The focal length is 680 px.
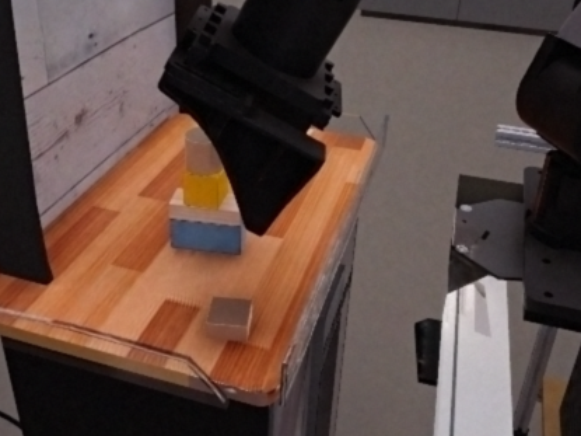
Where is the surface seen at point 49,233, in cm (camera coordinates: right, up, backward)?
(-20.8, -1.3, -58.4)

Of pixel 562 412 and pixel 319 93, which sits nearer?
pixel 319 93

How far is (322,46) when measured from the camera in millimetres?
375

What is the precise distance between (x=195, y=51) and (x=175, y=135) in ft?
1.337

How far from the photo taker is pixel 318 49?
375 mm

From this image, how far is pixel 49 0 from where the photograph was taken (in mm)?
530

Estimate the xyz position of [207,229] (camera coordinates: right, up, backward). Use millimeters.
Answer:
(-68, -9, -558)

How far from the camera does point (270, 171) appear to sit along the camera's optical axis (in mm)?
402

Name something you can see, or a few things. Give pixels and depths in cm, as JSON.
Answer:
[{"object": "blue block", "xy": [192, 232], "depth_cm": 56.1}, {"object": "small wooden block", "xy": [234, 320], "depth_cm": 47.9}, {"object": "long flat wooden block", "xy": [221, 216], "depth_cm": 55.0}]

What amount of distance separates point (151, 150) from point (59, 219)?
0.151 metres

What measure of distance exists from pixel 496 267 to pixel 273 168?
20.8 centimetres

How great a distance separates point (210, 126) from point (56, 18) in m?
0.252

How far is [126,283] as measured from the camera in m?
0.531

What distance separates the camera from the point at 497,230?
557 millimetres

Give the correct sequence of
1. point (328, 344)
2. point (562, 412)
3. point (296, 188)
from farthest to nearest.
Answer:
1. point (562, 412)
2. point (328, 344)
3. point (296, 188)

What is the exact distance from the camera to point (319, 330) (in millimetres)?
641

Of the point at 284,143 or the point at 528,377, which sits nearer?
the point at 284,143

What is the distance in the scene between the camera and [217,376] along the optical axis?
1.493 feet
